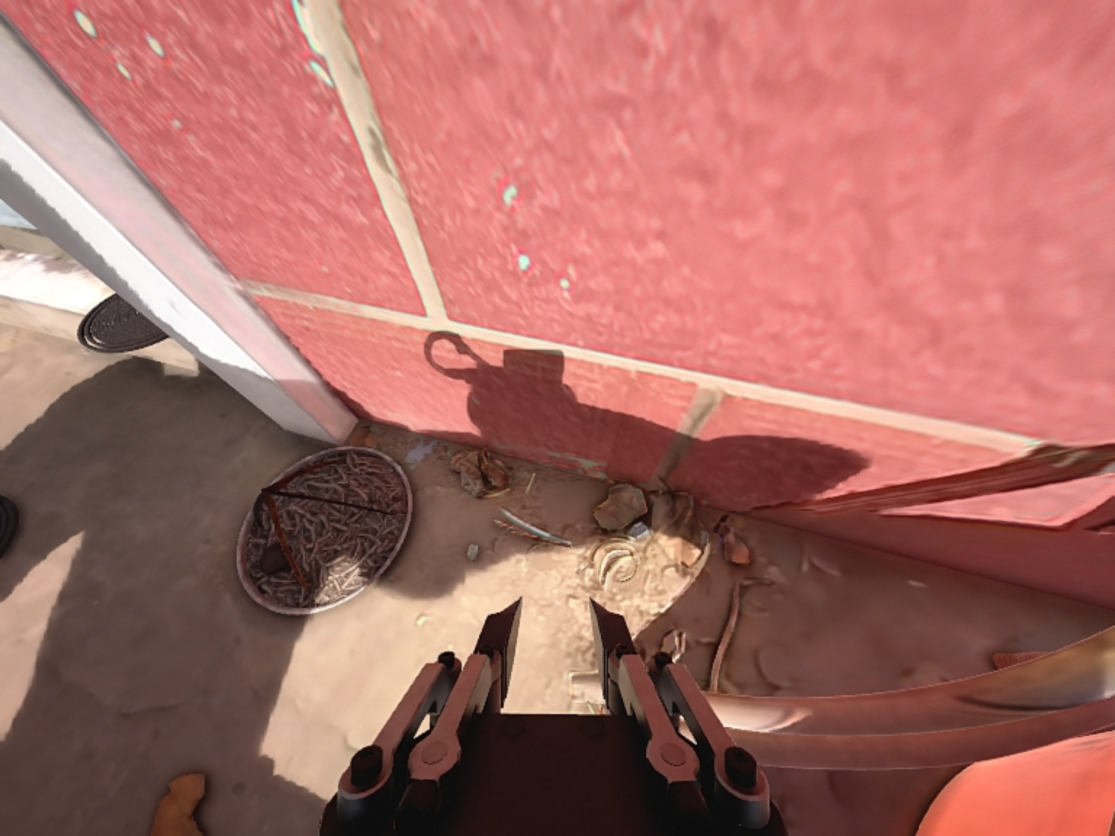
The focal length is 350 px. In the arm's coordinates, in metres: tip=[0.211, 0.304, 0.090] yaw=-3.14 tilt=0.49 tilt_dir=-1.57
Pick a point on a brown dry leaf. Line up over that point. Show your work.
Brown dry leaf: at (182, 798)
Going straight down, the gripper lands at: (556, 613)
Offset right in the picture ≈ -0.267 m
Offset up in the picture ≈ -0.117 m
Picture right, in the arm's axes = (cos(yaw), sin(yaw)) = (cos(-3.14), sin(-3.14)) = (-1.000, -0.002)
Picture up, in the arm's axes = (-sin(yaw), cos(yaw)) = (0.002, -1.000)
Move = offset right · picture right + offset up · picture up = -0.267 · (-1.000, -0.002) + (-0.117) · (0.002, -1.000) = (0.267, 0.118) m
New position = tip + move = (0.211, 0.304) + (0.267, 0.118) = (0.478, 0.422) m
Length of the move = √(0.267² + 0.118²) = 0.292 m
Lined up before moving (within 0.02 m)? 0.292 ≥ 0.02, so no
